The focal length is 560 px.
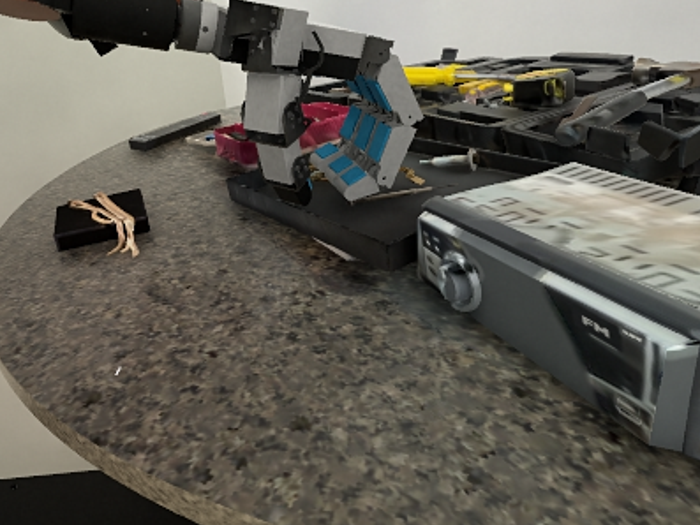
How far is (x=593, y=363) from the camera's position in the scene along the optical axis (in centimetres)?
29.7

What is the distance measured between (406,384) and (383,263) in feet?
0.404

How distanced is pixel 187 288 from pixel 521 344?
8.96 inches

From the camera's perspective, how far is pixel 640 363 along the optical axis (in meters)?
0.274

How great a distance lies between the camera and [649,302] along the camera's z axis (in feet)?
0.905

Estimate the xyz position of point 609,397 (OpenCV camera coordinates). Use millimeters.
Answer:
(111, 58, 295)

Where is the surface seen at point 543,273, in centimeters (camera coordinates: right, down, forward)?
(9.2, 0.3, 31.3)

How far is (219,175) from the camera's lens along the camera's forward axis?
64.7 cm

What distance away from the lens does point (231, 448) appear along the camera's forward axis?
0.281m

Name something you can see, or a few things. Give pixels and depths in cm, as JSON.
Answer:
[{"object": "tape measure", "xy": [531, 92], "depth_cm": 66.9}, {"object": "black remote control", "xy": [180, 131], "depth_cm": 80.7}, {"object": "silver car radio", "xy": [697, 326], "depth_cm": 25.8}]

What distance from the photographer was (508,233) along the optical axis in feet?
1.132

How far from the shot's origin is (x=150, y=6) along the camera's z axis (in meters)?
0.384

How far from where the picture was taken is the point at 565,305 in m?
0.301

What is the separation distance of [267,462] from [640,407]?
0.536ft
